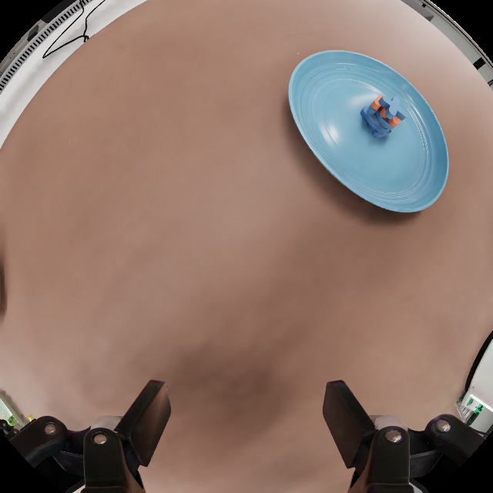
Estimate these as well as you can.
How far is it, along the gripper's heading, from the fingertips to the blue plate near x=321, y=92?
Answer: about 8.4 cm
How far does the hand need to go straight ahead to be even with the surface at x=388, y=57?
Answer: about 8.6 cm
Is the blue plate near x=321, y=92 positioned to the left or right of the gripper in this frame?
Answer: right
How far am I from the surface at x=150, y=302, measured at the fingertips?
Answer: about 13.2 cm
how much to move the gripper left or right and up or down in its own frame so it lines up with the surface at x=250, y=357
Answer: right: 0.3 cm; down: 2.9 cm
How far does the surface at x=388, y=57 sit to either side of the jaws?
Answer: right: 21.8 cm
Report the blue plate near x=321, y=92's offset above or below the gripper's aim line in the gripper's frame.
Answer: up: 23.7 cm
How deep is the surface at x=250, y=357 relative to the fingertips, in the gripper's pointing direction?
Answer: about 9.3 cm
